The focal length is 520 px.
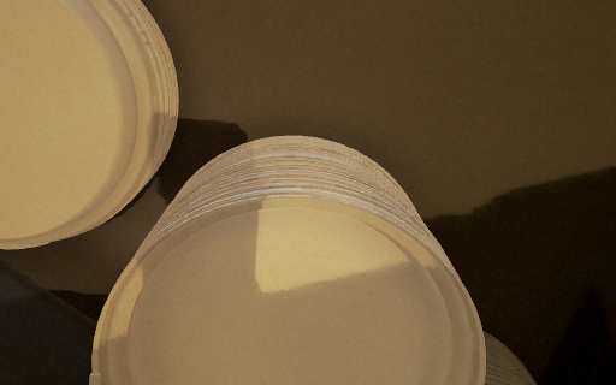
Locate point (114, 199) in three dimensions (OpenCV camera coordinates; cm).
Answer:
(-5.8, 0.2, 15.8)

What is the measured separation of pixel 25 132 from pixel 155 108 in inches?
1.38

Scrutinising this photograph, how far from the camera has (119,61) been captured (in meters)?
0.142

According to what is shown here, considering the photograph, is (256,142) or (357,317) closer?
(357,317)

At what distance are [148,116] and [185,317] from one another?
0.058 m

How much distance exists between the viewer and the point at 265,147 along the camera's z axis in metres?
0.154

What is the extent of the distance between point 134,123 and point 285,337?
73 mm

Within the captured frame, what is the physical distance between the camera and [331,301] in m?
0.135

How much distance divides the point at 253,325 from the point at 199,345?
16 millimetres

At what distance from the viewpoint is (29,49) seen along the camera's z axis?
0.444 ft

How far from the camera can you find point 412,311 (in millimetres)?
137

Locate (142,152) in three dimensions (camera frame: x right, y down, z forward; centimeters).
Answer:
(-4.9, -1.2, 15.4)

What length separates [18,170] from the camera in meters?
0.145

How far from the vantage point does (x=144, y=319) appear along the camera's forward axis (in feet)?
0.444

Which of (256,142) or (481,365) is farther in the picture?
(256,142)

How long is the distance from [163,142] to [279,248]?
0.060 m

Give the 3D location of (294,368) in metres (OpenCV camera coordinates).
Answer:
(-0.004, 0.048, 0.142)

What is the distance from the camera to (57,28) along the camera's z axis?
0.439 ft

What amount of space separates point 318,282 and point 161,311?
41mm

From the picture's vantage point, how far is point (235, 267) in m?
0.132

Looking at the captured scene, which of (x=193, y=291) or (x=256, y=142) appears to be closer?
(x=193, y=291)
